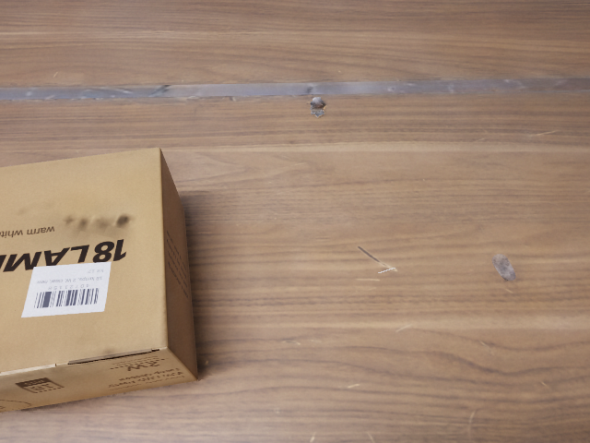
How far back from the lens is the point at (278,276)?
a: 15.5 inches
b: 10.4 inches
a
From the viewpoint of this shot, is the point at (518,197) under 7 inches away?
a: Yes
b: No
b
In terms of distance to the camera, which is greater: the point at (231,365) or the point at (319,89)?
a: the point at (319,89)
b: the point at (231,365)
a
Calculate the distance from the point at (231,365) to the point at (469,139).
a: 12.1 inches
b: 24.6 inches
a
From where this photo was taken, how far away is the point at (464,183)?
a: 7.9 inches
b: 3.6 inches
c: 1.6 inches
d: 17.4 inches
d
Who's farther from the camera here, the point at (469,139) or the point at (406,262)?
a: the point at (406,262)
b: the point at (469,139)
b
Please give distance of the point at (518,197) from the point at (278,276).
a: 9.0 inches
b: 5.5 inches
a
